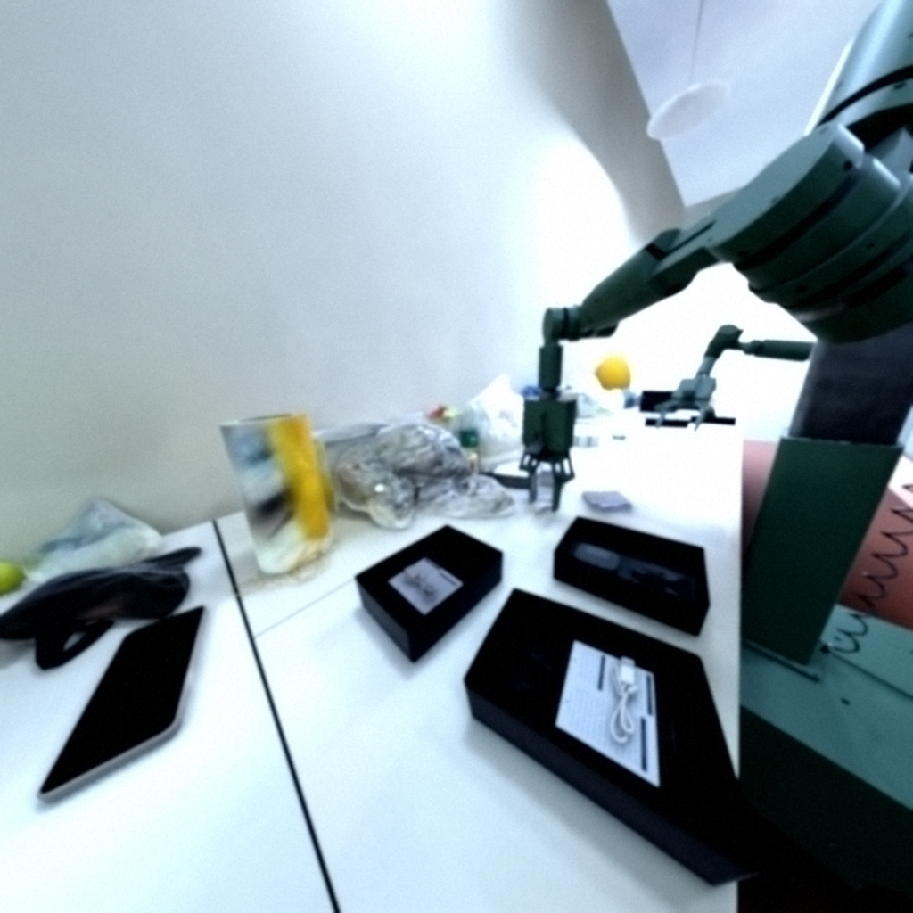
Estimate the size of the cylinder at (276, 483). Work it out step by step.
Actual size ~ 26.2 cm
Endpoints: (261, 415), (295, 568)
Apparent size = sqrt((295 - 261)**2 + (568 - 415)**2) = 157 px
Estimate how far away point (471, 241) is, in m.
1.036
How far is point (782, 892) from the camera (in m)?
0.545
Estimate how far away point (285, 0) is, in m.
0.571
